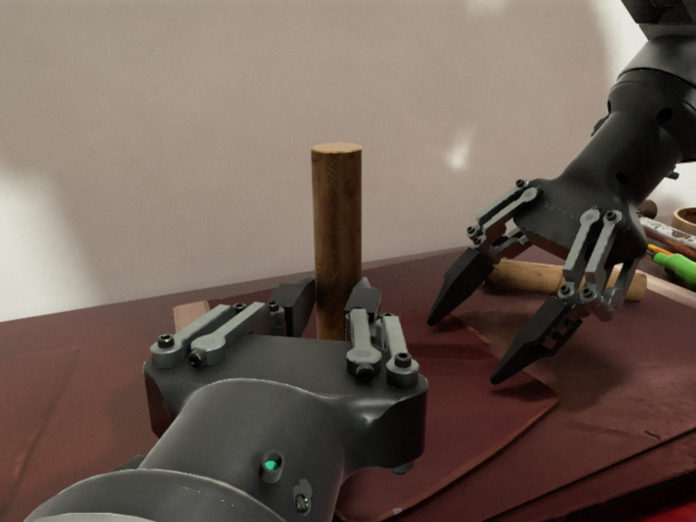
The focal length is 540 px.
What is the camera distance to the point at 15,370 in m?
0.355

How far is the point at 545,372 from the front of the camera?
0.334 meters

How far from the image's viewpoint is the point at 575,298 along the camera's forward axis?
297 millimetres

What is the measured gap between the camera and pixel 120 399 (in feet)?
1.068

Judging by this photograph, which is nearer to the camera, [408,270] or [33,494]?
[33,494]

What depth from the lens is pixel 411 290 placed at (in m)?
0.442

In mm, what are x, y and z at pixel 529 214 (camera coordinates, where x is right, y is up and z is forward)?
(117, 30, 350)

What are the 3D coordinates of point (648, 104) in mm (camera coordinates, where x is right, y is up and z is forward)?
(173, 90, 312)

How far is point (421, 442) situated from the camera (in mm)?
169

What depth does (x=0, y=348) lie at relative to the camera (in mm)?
380

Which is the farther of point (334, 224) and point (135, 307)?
point (135, 307)

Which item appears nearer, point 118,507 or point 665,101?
point 118,507

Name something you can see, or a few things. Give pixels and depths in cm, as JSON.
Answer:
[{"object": "light wooden dowel", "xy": [346, 211], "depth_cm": 24.7}, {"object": "green screwdriver", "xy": [681, 271], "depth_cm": 46.1}]

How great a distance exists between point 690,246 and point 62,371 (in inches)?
21.06

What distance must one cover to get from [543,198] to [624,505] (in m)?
0.181

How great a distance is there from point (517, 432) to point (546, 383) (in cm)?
5.7

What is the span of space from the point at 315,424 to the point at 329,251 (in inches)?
4.88

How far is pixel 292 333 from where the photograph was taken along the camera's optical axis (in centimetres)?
23.1
